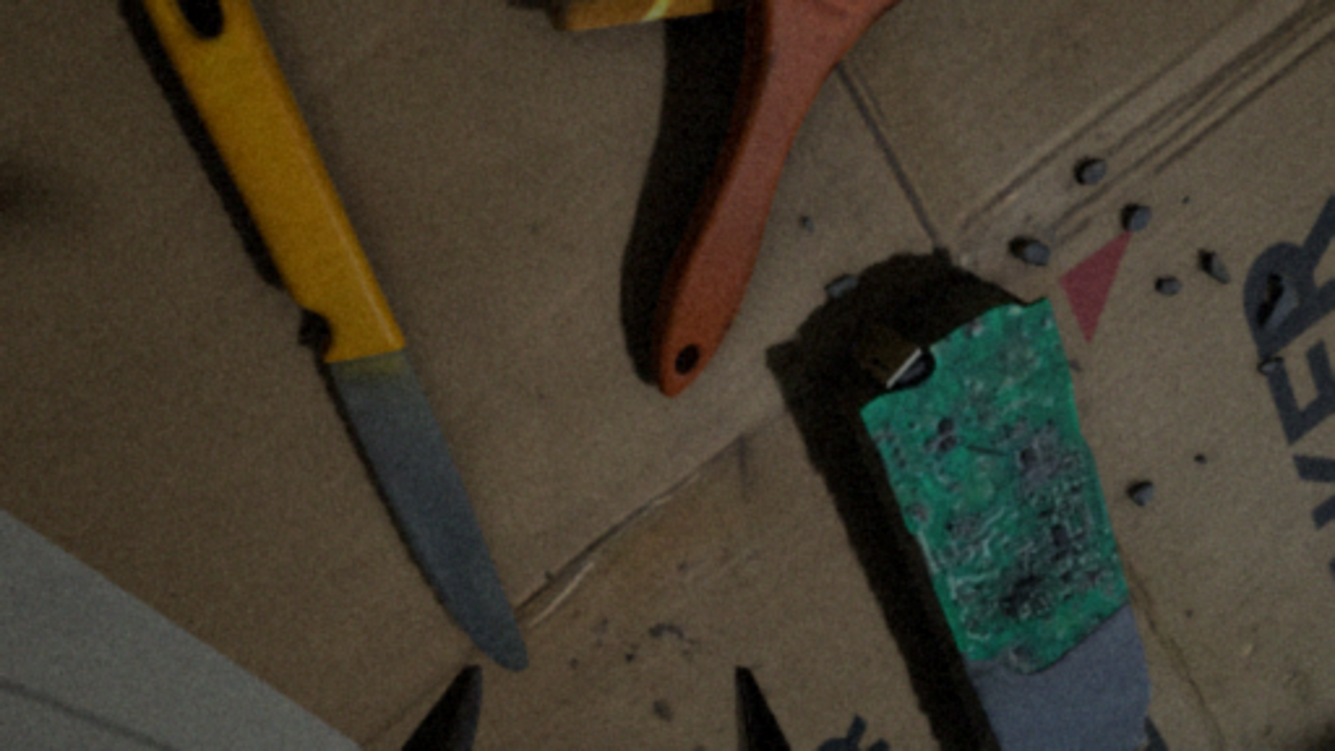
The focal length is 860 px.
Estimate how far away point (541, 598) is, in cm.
28.9
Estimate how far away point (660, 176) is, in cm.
24.3
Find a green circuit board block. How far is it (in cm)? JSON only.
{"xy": [1036, 507], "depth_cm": 29.5}
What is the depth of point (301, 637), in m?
0.270
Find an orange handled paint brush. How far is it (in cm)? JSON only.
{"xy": [801, 48], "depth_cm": 21.4}
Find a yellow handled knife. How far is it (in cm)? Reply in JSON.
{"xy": [426, 488], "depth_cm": 25.5}
